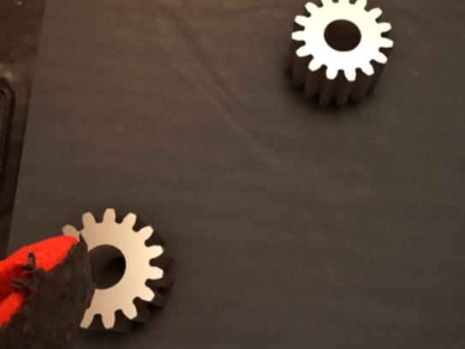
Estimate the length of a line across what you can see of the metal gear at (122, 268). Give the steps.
Actual size ≈ 4.0 cm
Edge pixels: (111, 207), (132, 319)
Size in pixels = √((132 − 111)² + (319 − 207)²) = 114 px
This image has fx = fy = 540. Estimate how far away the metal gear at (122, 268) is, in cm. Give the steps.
Depth = focal length × actual size / size in pixels = 540 × 4.0 / 114 = 18.9 cm
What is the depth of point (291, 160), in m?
0.23
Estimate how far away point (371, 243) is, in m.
0.22
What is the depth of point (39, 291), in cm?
6.8
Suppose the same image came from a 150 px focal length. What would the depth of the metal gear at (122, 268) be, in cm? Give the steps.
Depth = focal length × actual size / size in pixels = 150 × 4.0 / 114 = 5.3 cm
